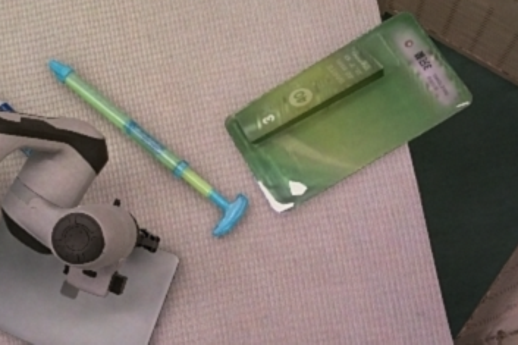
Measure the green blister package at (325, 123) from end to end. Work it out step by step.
Physical size: about 37.0 cm
Endpoints: (249, 169), (441, 54)
Size in pixels = sqrt((441 - 249)^2 + (169 - 54)^2) = 224 px
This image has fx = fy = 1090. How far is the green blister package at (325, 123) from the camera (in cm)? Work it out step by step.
Depth = focal length * physical size / size in pixels = 1090 * 37.0 / 224 = 180.0 cm
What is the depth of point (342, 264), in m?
1.718
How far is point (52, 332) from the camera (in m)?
1.736
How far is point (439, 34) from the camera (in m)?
2.453
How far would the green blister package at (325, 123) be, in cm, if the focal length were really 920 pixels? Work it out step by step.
Depth = focal length * physical size / size in pixels = 920 * 37.0 / 224 = 152.0 cm
